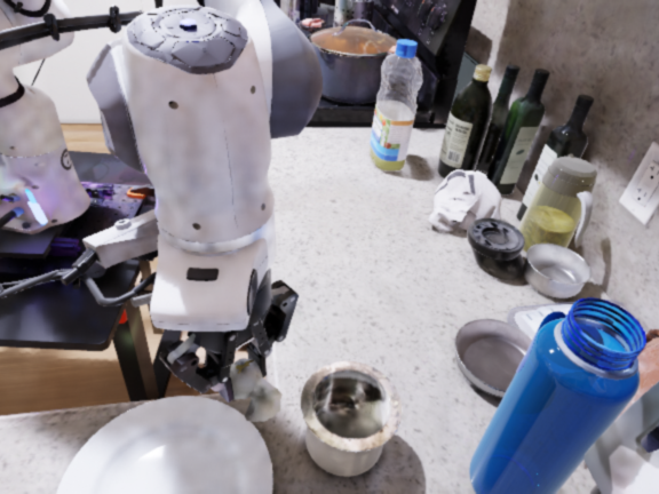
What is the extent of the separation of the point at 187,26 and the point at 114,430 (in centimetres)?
46.8

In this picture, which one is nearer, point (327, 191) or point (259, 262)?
point (259, 262)

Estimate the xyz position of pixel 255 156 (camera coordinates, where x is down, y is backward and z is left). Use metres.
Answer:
(-0.058, -0.313, 0.047)

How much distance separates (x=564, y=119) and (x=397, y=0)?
0.767m

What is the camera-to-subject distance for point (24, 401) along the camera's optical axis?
1541 millimetres

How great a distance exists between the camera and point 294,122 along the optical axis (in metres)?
0.409

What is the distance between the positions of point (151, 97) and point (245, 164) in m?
0.066

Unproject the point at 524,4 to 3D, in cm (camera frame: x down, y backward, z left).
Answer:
(-54.0, -107.5, -43.3)

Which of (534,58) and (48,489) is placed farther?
(534,58)

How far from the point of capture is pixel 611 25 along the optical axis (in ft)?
2.747

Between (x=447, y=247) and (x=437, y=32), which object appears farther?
(x=437, y=32)

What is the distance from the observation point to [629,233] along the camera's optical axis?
80.4 cm

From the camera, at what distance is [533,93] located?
95.4 cm

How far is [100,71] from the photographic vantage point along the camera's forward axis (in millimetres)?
342

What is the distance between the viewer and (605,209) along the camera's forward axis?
853 mm

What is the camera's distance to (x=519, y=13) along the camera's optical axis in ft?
3.587

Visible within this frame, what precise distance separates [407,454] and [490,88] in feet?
3.165
